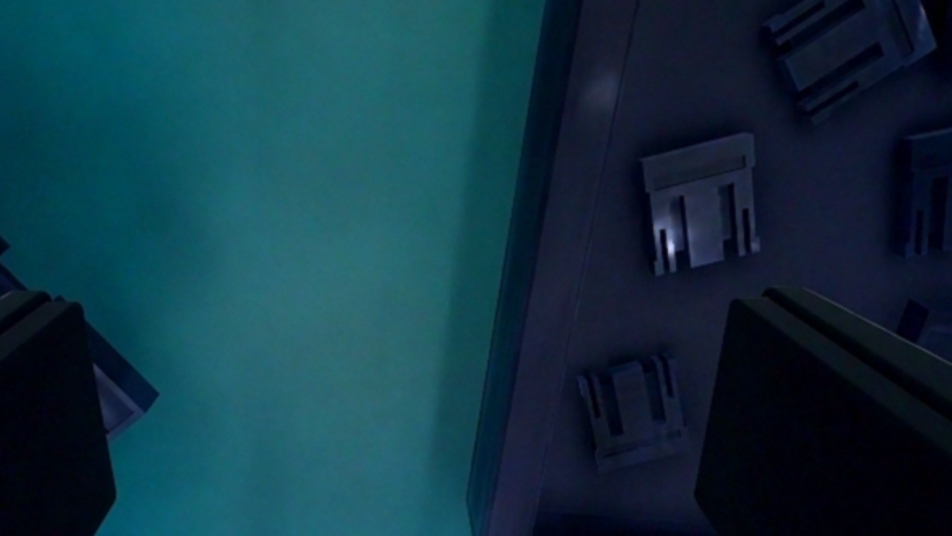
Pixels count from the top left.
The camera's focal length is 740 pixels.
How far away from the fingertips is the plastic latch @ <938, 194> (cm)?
11.5
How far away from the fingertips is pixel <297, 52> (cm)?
8.9
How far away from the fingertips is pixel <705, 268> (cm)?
8.9
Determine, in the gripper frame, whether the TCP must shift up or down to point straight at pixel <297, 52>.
up
